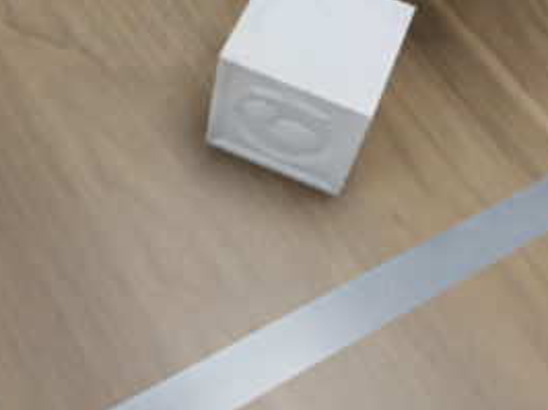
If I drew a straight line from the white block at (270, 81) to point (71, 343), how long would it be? 104mm
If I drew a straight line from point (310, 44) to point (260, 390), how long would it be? 113mm
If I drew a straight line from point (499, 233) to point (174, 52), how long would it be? 142mm
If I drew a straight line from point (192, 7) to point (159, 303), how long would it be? 131mm
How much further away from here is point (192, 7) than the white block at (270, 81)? 75mm
